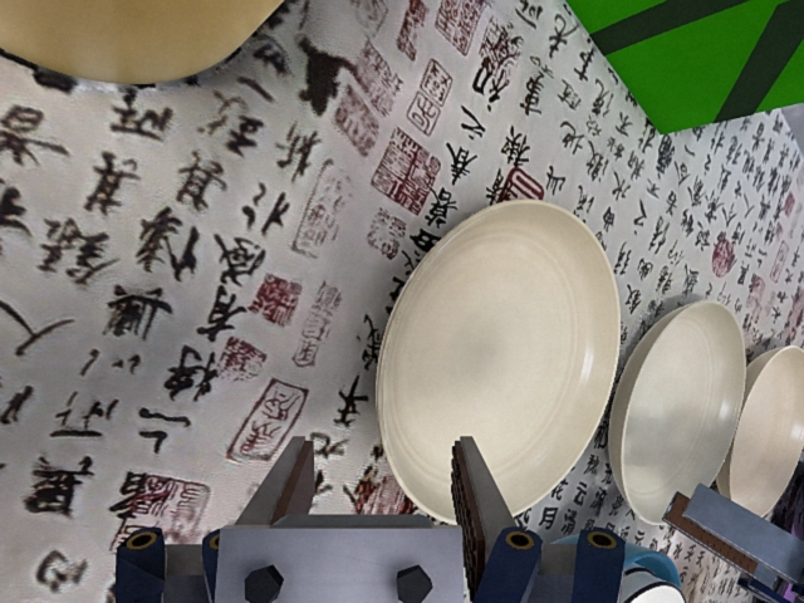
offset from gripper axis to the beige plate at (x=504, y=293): 7 centimetres to the right, 4 centimetres up
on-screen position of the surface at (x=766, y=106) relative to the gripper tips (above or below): Above
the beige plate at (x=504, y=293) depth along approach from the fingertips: 14 centimetres
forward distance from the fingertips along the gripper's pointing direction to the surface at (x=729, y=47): 15 centimetres
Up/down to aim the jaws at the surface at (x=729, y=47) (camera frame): Up
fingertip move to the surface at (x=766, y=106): 24 centimetres to the right, 16 centimetres up, 18 centimetres forward
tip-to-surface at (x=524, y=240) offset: 8 centimetres to the right, 7 centimetres up, 15 centimetres forward
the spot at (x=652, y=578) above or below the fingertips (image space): Below
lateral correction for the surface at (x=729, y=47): Right
